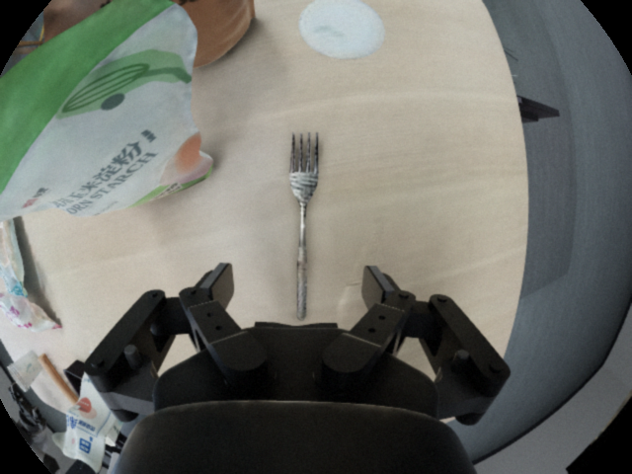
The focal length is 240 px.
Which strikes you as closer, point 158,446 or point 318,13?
point 158,446

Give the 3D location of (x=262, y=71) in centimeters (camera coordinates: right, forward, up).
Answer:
(-4.6, 17.1, 14.0)

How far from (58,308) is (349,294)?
17.51 inches

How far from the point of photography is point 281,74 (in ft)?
0.569

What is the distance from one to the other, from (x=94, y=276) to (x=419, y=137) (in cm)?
38.9

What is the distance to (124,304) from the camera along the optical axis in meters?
0.222

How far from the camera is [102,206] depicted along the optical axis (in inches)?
4.62

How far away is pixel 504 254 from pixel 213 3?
35.7cm

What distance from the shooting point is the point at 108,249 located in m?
0.203

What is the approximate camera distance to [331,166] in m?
0.197

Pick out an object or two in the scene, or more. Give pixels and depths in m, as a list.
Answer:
- white round disc (338, 33): 0.162 m
- metal fork (302, 183): 0.197 m

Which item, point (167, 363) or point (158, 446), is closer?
point (158, 446)

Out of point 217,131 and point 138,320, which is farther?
point 217,131

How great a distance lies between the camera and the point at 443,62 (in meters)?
0.173

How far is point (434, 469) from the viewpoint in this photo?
0.018 metres

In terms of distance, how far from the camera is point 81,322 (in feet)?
0.747

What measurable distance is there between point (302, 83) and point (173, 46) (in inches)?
5.17

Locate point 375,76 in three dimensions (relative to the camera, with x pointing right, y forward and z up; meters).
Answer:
(0.052, 0.177, 0.140)
